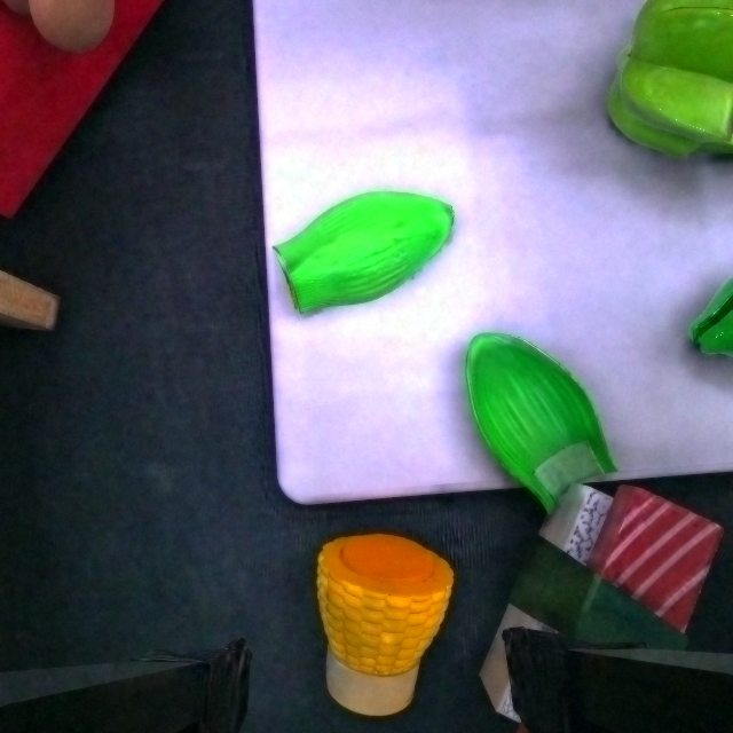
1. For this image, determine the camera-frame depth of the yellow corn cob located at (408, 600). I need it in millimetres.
142 mm
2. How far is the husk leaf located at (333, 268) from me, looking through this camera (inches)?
6.8 in
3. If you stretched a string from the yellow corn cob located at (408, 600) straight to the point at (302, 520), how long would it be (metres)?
0.051 m
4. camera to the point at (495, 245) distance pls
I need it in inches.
7.2 in
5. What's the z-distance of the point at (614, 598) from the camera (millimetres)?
141 mm
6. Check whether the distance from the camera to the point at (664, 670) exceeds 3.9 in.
No
